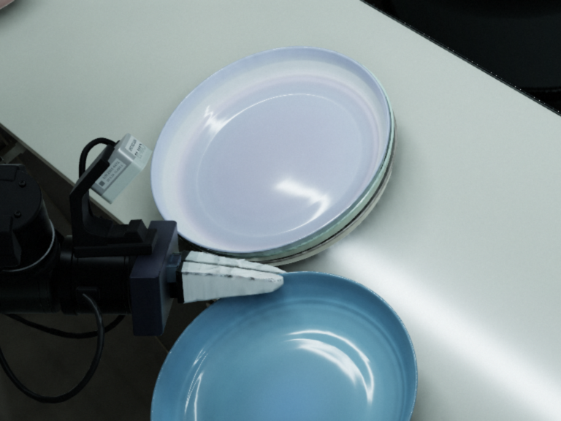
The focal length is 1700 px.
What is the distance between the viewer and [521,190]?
1.27 metres

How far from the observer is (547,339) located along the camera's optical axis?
119.1 cm

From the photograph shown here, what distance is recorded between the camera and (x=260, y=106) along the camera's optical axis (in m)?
1.37

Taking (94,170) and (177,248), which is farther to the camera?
(177,248)

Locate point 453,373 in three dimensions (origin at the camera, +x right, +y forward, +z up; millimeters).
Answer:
(122, 1200, -114)

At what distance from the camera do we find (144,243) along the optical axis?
1.22m

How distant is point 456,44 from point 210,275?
0.965 ft

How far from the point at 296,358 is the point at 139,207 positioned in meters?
0.23

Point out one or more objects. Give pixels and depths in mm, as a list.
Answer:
- purple dish [272,177]: 1317 mm

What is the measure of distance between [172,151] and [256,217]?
10.1cm

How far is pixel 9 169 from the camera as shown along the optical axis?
1.19 metres

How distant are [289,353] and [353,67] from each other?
0.802 feet

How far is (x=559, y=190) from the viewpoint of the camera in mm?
1256

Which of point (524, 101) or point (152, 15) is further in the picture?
point (152, 15)

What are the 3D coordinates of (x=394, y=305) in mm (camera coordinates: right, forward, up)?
(84, 1247, -69)

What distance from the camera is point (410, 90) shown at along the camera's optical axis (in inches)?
53.23

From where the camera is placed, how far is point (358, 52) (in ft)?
4.57
